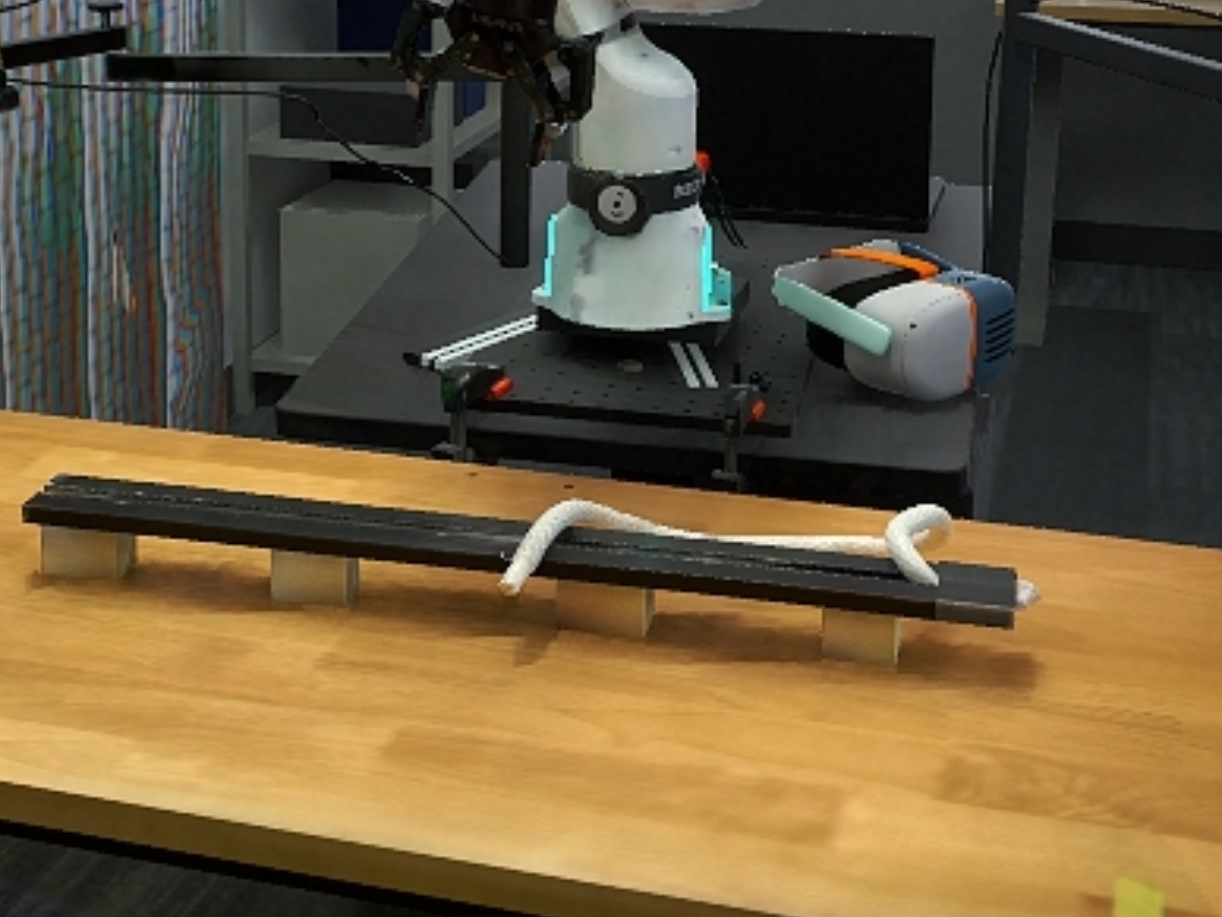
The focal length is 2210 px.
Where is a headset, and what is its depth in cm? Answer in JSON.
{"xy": [880, 341], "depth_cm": 191.9}
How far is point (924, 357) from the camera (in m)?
1.919
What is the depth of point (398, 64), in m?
1.631
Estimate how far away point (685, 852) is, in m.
1.191
